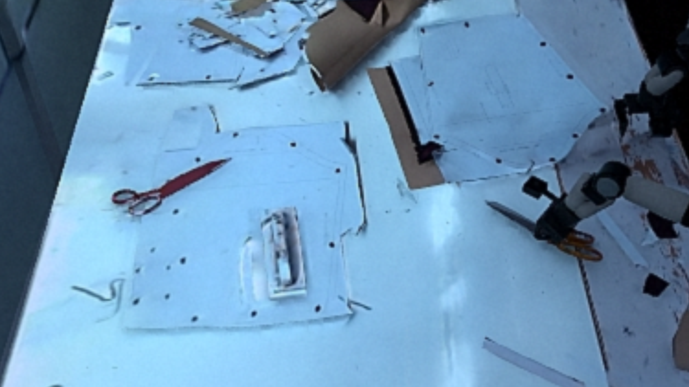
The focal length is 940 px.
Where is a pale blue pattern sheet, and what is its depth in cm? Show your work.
Pixel: (447, 94)
Opposite edges: (386, 122), (573, 71)
Apparent size = sqrt((573 - 386)**2 + (122 - 71)**2) = 194 px
Physical size ~ 53.7 cm
Depth = focal length * physical size / apparent size = 940 * 53.7 / 194 = 260.2 cm
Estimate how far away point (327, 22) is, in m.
2.725
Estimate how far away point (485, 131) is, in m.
2.393
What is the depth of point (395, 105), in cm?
250.6
